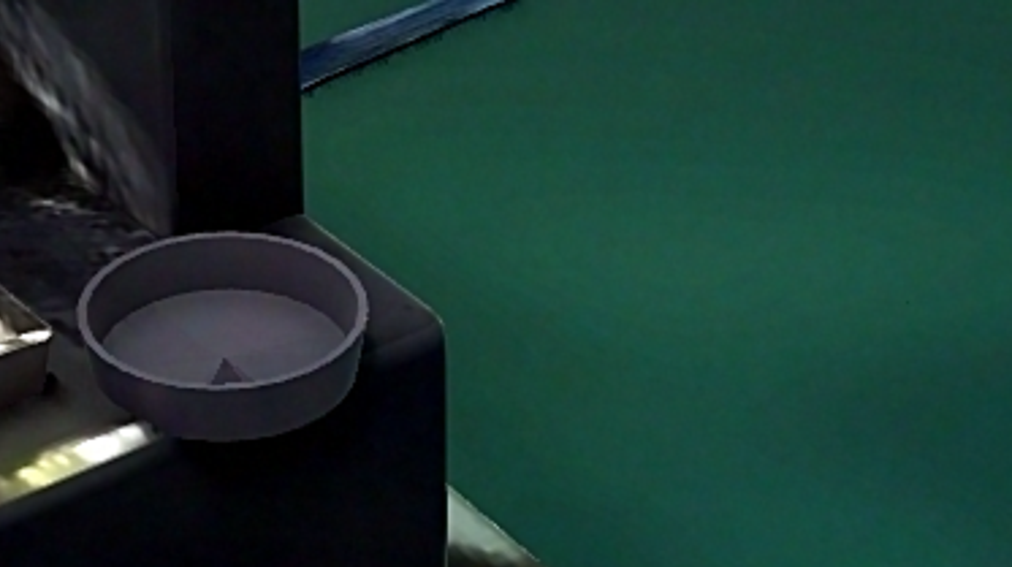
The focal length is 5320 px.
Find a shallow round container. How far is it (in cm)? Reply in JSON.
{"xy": [250, 335], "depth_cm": 89.1}
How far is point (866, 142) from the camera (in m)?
1.143
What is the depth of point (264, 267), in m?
0.899
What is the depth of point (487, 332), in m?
1.082
